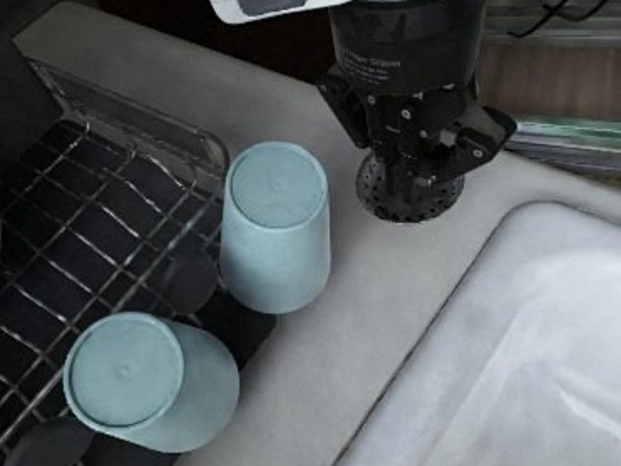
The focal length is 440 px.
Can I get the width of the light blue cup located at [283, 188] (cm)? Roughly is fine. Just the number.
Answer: 6
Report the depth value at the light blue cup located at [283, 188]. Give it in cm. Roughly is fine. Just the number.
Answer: 24
